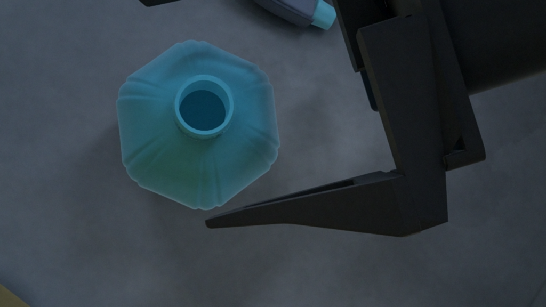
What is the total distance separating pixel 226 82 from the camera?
0.866 feet

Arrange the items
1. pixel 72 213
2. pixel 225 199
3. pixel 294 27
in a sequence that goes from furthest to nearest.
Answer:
pixel 294 27 > pixel 72 213 > pixel 225 199

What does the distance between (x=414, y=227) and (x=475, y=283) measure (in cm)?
22.6

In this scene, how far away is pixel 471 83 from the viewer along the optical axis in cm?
22.3

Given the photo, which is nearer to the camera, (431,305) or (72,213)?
(72,213)

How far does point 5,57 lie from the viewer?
373 mm

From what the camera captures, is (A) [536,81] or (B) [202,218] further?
(A) [536,81]

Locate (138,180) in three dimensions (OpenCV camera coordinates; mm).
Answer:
(-65, 13, 303)

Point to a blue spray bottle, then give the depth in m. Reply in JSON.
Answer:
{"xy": [192, 157], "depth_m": 0.265}

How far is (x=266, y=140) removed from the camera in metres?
0.29

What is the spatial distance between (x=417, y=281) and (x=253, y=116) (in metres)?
0.19

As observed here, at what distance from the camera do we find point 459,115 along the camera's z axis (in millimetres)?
206

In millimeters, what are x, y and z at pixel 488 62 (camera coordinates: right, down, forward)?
(75, -31, 217)

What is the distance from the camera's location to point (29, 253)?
1.207 feet

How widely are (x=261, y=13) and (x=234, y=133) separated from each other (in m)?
0.16

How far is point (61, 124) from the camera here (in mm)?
375

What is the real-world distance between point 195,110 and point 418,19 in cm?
20.3

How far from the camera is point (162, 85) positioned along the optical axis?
0.27 m
